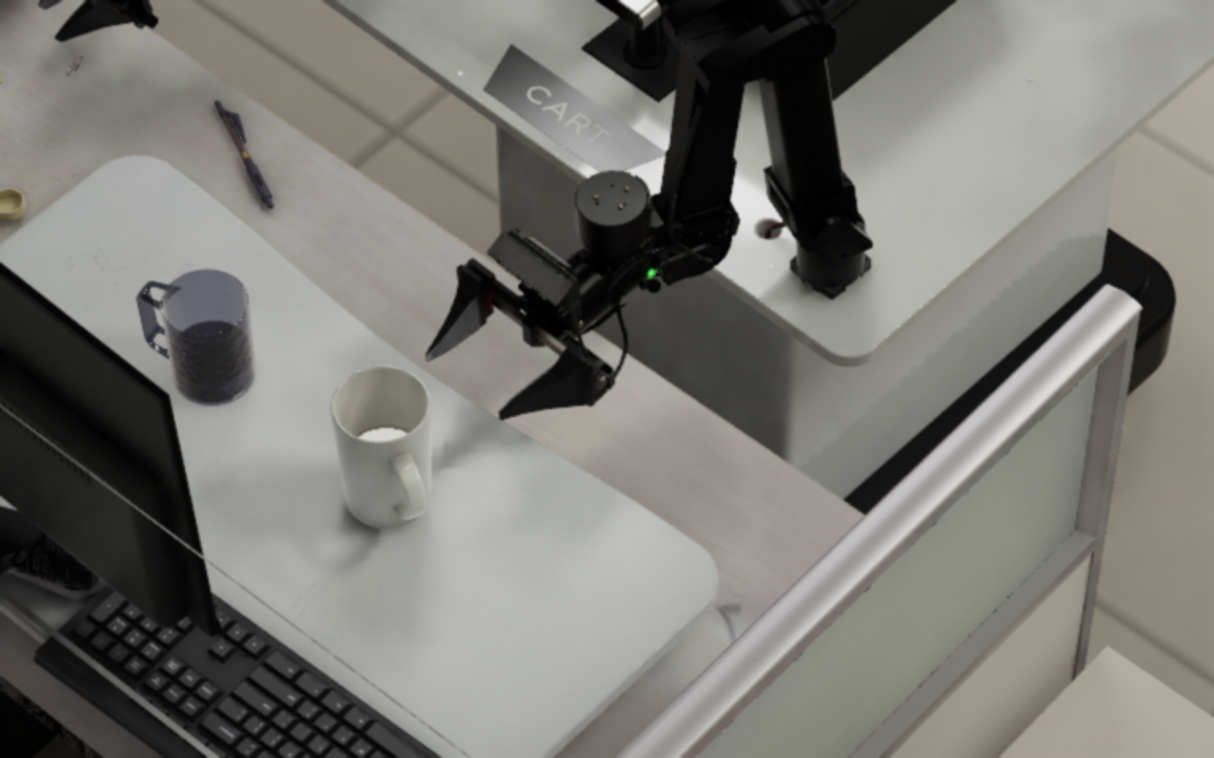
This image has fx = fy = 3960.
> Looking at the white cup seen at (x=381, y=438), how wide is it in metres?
About 0.08 metres, judging by the image.
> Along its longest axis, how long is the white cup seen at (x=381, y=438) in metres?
I'd put the white cup seen at (x=381, y=438) at 0.14 metres.
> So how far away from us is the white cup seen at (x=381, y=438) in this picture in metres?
It's 3.34 metres away.
